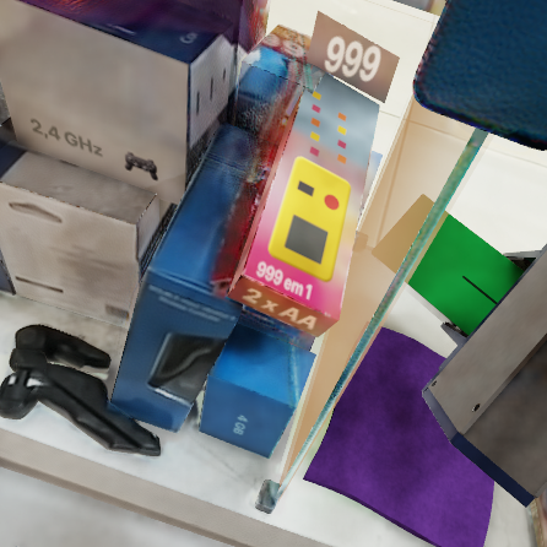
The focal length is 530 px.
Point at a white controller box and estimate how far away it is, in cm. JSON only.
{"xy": [97, 37], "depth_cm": 32.0}
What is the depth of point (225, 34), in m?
0.352
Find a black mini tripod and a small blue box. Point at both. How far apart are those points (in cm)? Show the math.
Black mini tripod: at (87, 397), depth ~ 42.2 cm
Small blue box: at (270, 369), depth ~ 37.1 cm
Gap in the image plane ~ 15.4 cm
Depth gap = 42.2 - 37.1 = 5.1 cm
Straight-line distance = sqrt(gap in the image plane**2 + depth gap**2) = sqrt(15.4**2 + 5.1**2) = 16.2 cm
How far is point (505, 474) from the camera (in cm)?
22.9
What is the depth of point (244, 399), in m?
0.372
